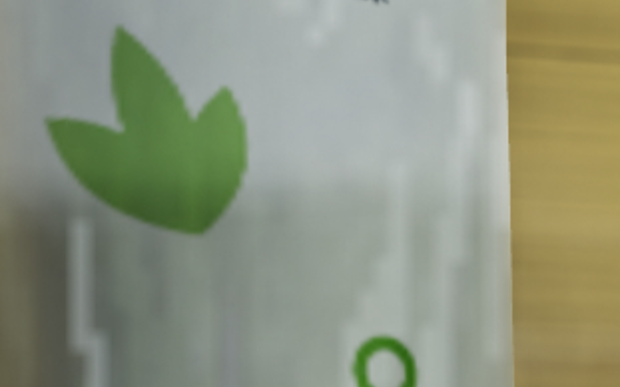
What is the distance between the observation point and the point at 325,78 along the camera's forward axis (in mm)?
92

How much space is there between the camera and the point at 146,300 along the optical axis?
8.6cm

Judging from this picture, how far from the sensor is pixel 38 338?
89 mm

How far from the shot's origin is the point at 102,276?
3.45 inches

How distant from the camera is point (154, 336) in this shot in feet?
0.280

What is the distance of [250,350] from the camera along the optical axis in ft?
0.277

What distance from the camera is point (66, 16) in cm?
9.5

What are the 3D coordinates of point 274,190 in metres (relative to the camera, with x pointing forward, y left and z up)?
(0.088, 0.002, 0.000)

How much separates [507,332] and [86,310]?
0.105ft

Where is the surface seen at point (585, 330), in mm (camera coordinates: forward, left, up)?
(156, -32, -16)

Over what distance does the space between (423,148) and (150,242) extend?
0.021 meters

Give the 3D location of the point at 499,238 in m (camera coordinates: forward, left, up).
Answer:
(0.100, -0.014, -0.003)

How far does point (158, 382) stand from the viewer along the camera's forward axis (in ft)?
0.277

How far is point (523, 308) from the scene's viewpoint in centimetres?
15.5
